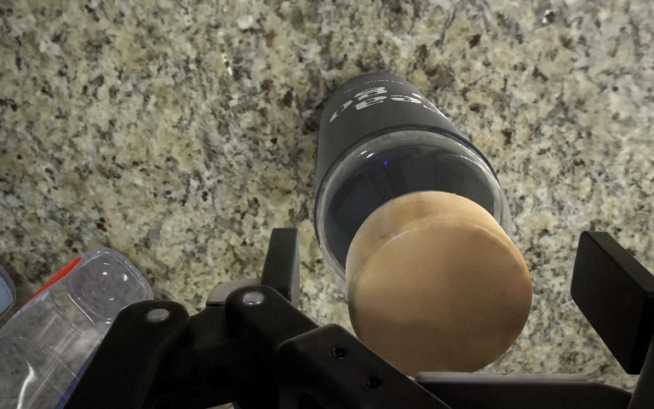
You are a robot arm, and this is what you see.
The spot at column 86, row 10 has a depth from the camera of 34.3 cm.
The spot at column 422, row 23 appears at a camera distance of 34.5 cm.
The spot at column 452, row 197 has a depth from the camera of 16.0 cm.
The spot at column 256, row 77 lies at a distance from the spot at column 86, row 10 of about 11.0 cm.
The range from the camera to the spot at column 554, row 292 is 40.8 cm.
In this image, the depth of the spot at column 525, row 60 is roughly 35.3 cm.
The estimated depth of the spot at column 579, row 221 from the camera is 38.9 cm.
